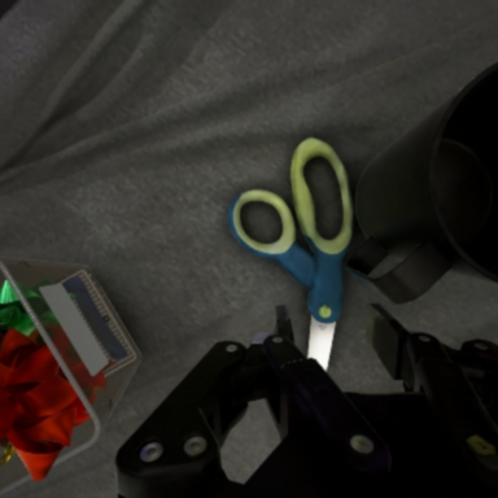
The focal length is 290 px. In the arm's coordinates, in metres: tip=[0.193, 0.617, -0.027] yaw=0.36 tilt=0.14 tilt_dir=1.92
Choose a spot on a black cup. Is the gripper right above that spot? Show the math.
Black cup: at (485, 202)
Where the gripper would land: (317, 305)
Error right in the image ≈ 0.094 m
Error up in the image ≈ 0.066 m
Image right, in the arm's axes = (cos(yaw), sin(yaw)) = (cos(0.36), sin(0.36)) = (0.936, 0.352)
Image up, in the arm's axes = (-sin(yaw), cos(yaw)) = (-0.352, 0.936)
Move = error right * image right + error up * image up = 0.094 * (0.936, 0.352) + 0.066 * (-0.352, 0.936) = (0.065, 0.095) m
Target = tip + move = (0.193, 0.617) + (0.065, 0.095) = (0.258, 0.712) m
Length of the move = sqrt(0.065^2 + 0.095^2) = 0.115 m
Lined up (within 0.02 m)? 0.115 >= 0.02, so no
